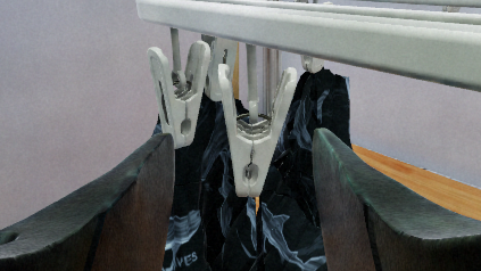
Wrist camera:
lateral correction for the surface at (329, 80) (inches; use signs: + is right):
2
fingertip distance (the surface at (267, 262)) (inches):
9
the surface at (329, 80) camera range (inches):
15
